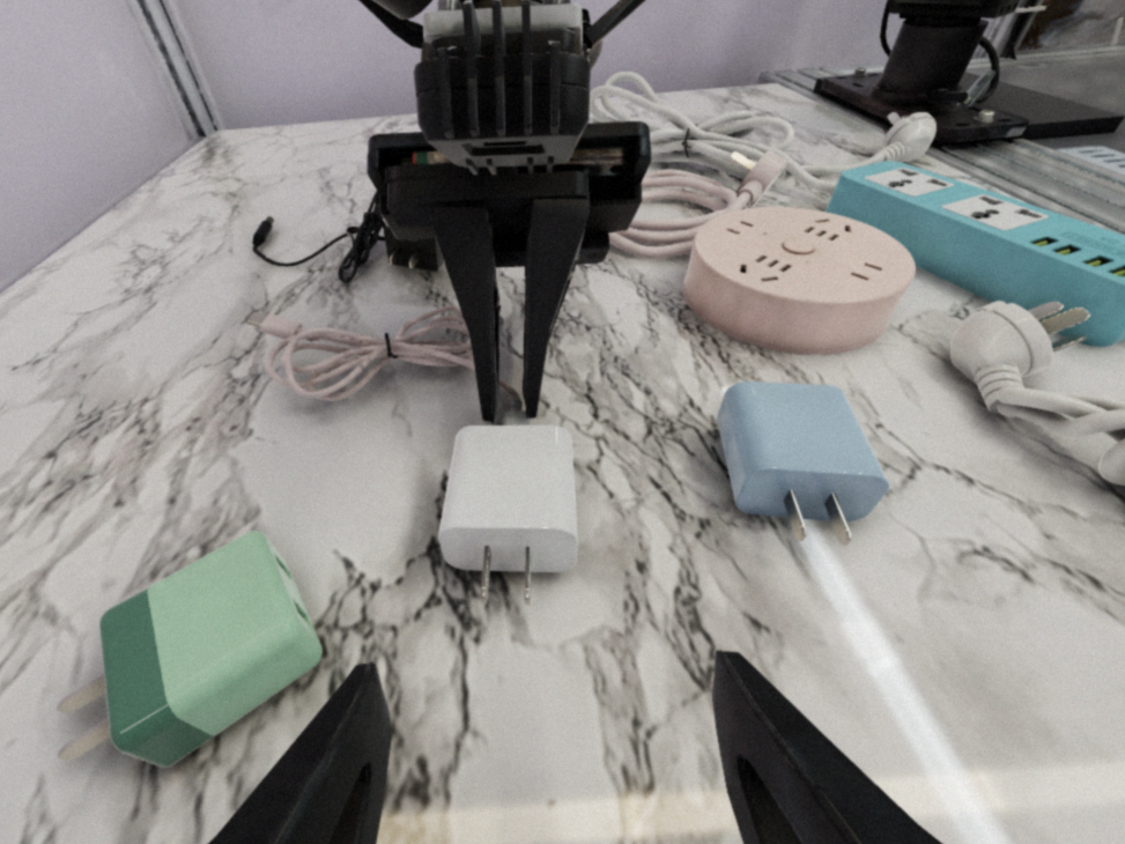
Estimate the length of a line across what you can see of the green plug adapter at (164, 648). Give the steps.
Real size ≈ 4.5 cm
Endpoints: (129, 597), (221, 731)
Size in pixels = √((221 - 129)² + (731 - 597)²) = 163 px
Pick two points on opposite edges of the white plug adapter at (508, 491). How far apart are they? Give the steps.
Real size ≈ 4.8 cm
Endpoints: (508, 425), (508, 570)
Size in pixels = 570 - 425 = 145 px
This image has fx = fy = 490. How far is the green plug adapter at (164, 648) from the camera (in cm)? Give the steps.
Depth = focal length × real size / size in pixels = 490 × 4.5 / 163 = 13.5 cm
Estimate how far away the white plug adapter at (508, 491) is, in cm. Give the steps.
Depth = focal length × real size / size in pixels = 490 × 4.8 / 145 = 16.2 cm
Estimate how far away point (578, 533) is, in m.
0.17
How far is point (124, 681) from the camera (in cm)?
12.2
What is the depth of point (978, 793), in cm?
11.7
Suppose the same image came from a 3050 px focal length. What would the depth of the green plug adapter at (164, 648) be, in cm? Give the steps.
Depth = focal length × real size / size in pixels = 3050 × 4.5 / 163 = 84.2 cm
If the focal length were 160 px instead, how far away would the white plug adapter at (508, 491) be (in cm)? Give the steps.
Depth = focal length × real size / size in pixels = 160 × 4.8 / 145 = 5.3 cm
